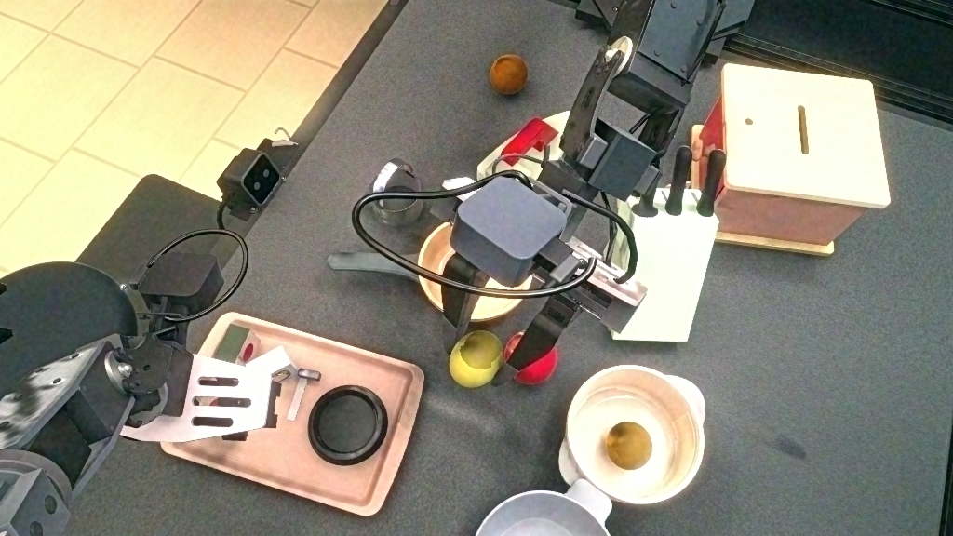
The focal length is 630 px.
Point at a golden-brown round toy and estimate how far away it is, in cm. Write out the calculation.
Pixel: (627, 435)
Opposite edges: (629, 421), (629, 469)
Span in pixels = 469 − 421 = 48 px
True span ≈ 4.1 cm
Depth = focal length × true span / span in pixels = 630 × 4.1 / 48 = 53.8 cm
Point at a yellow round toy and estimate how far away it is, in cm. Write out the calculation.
Pixel: (481, 361)
Opposite edges: (455, 380), (497, 337)
Span in pixels = √((497 − 455)² + (380 − 337)²) = 60 px
True span ≈ 4.3 cm
Depth = focal length × true span / span in pixels = 630 × 4.3 / 60 = 45.1 cm
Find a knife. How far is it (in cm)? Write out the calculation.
Pixel: (676, 206)
Opposite edges: (671, 215), (685, 146)
Span in pixels = √((685 − 671)² + (215 − 146)²) = 70 px
True span ≈ 6.0 cm
Depth = focal length × true span / span in pixels = 630 × 6.0 / 70 = 54.0 cm
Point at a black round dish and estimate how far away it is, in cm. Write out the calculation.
Pixel: (353, 437)
Opposite edges: (347, 385), (347, 466)
Span in pixels = 466 − 385 = 81 px
True span ≈ 7.3 cm
Depth = focal length × true span / span in pixels = 630 × 7.3 / 81 = 56.8 cm
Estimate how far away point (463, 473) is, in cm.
58.1
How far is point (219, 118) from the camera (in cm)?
168.9
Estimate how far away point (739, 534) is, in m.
0.562
